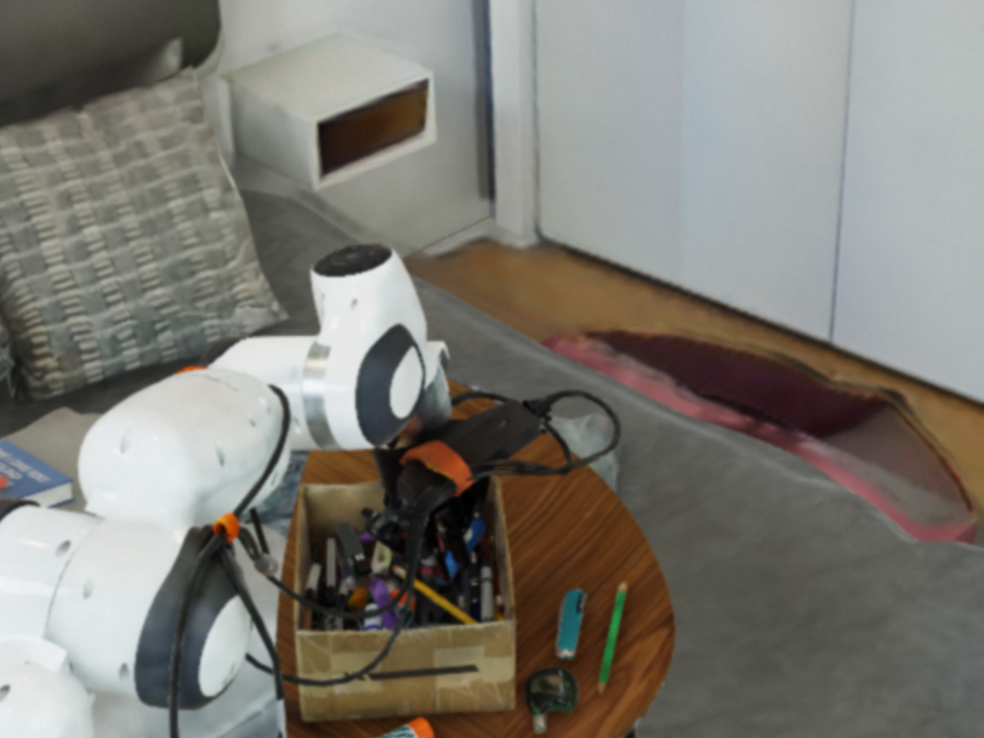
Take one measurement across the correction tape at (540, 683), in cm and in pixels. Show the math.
Physical size ~ 5.1 cm
Edge pixels: (526, 705), (577, 689)
Size in pixels = sqrt((577 - 526)**2 + (705 - 689)**2) = 53 px
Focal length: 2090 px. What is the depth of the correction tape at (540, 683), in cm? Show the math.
Distance from the camera = focal length * physical size / size in pixels = 2090 * 5.1 / 53 = 201.1 cm
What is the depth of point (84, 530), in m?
1.37
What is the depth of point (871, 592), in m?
2.83
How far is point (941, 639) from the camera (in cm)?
275.3
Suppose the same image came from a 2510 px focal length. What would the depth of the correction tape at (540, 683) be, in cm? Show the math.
Distance from the camera = focal length * physical size / size in pixels = 2510 * 5.1 / 53 = 241.5 cm
